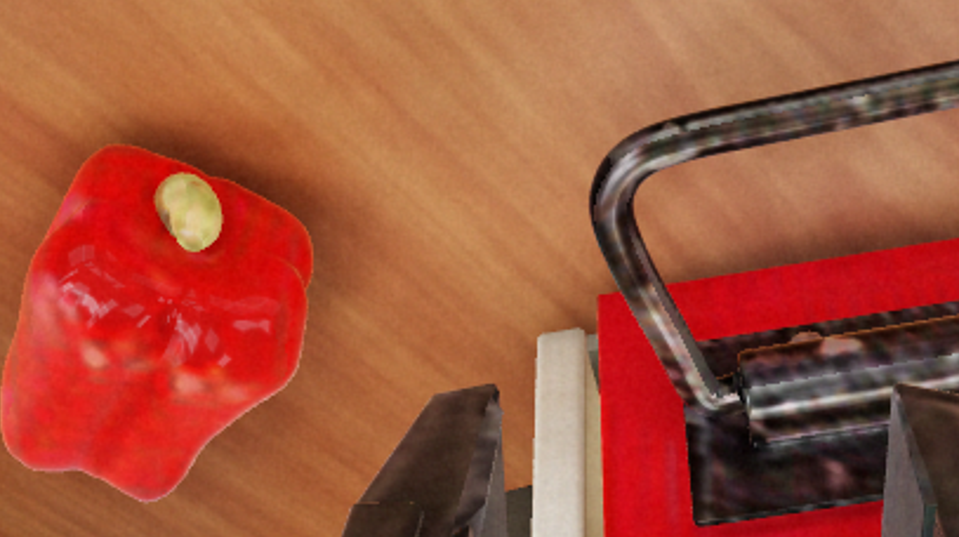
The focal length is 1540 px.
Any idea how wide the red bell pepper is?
about 45 mm
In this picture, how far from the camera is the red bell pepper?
about 253 mm
